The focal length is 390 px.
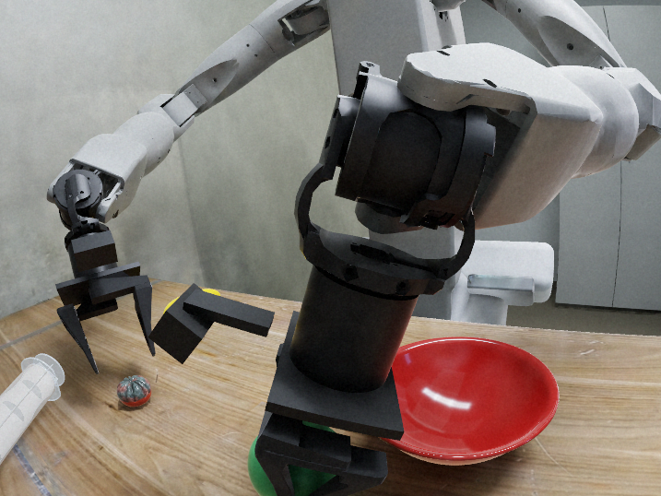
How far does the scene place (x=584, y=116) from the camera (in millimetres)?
179

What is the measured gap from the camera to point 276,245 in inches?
59.92

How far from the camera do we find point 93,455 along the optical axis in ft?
0.97

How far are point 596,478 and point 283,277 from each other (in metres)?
1.41

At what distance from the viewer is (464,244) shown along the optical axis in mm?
180

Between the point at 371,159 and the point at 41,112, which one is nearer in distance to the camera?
the point at 371,159

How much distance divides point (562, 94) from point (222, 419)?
39.2 cm

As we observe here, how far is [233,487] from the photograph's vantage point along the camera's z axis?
26.7 cm

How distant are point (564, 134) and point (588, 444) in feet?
0.82

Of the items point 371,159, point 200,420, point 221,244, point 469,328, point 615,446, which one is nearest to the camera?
point 371,159

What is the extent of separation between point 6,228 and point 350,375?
3.051 feet

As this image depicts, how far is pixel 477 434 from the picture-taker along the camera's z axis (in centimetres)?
28.6

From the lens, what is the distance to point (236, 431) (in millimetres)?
339

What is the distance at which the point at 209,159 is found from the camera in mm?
1232

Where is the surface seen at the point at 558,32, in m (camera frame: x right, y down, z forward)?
(0.348, -0.326, 0.467)

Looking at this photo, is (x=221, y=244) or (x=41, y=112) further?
(x=221, y=244)

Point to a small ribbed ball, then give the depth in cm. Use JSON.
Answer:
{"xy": [127, 388], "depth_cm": 37.0}

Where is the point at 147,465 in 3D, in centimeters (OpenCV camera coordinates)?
(-16.3, 19.5, 28.9)
